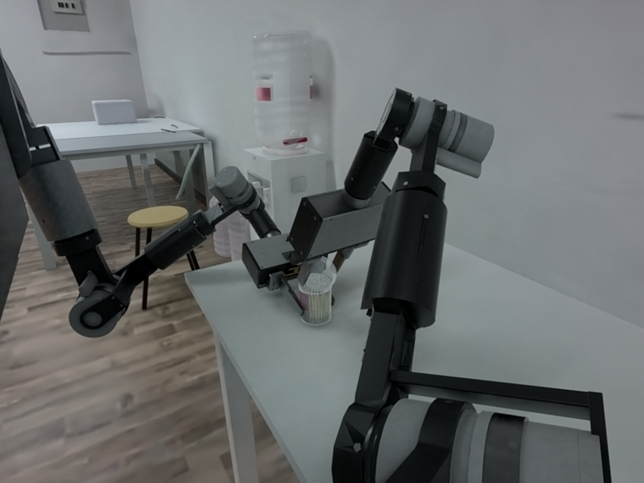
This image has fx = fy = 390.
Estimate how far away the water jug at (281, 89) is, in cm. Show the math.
Real size ≈ 25.2 cm
Edges: (253, 89), (312, 89)
Size in the image = 312 - 253 = 59 px
Distance from the camera = focal length * real size / size in the image = 390 * 25.2 / 59 = 166.6 cm
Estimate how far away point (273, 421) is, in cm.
48.0
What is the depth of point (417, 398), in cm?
51.2
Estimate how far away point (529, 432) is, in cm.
21.6
